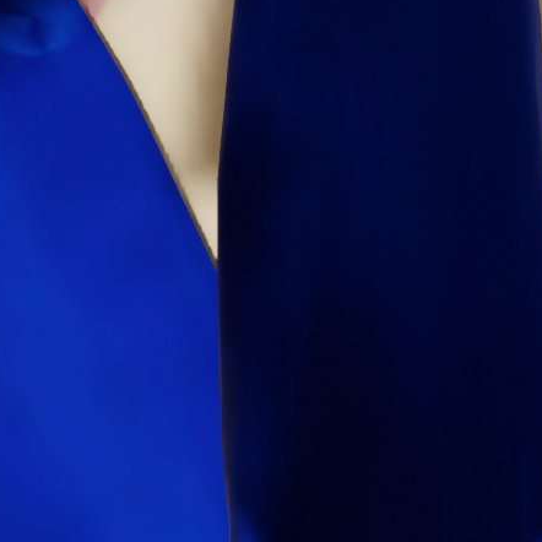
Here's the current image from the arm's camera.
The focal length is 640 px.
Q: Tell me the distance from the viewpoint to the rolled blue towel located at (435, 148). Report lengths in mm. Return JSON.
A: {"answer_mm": 90}
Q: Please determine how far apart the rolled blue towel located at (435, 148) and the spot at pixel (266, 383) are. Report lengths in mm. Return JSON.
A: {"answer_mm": 42}
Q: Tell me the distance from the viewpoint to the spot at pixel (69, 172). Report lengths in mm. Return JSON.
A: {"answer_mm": 216}
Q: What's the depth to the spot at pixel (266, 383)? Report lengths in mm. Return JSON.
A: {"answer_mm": 94}
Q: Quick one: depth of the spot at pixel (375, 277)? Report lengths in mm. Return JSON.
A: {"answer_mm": 87}
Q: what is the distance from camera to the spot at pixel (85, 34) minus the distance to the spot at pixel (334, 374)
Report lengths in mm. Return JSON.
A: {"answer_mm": 141}
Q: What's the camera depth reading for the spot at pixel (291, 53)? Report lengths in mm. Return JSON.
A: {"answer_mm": 101}
